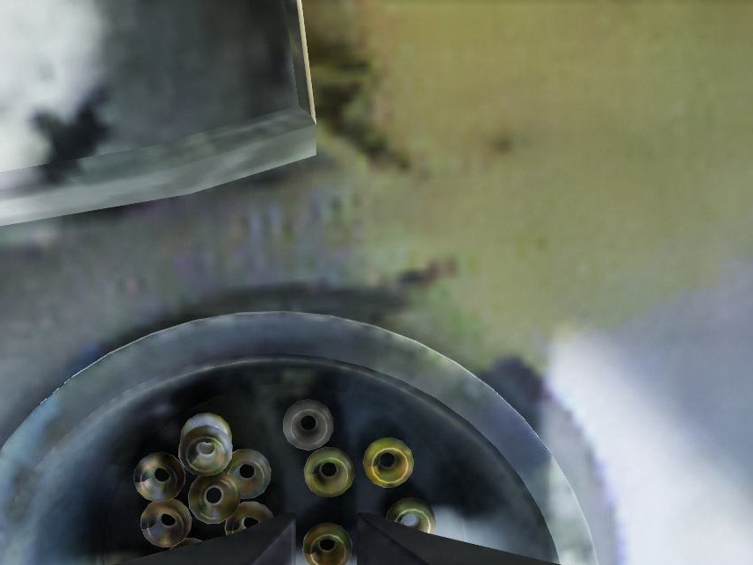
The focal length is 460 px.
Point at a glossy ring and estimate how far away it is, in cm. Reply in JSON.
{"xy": [329, 561], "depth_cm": 10.4}
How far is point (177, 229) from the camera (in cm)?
7.8
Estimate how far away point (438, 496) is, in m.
0.105
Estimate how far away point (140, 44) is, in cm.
5.9
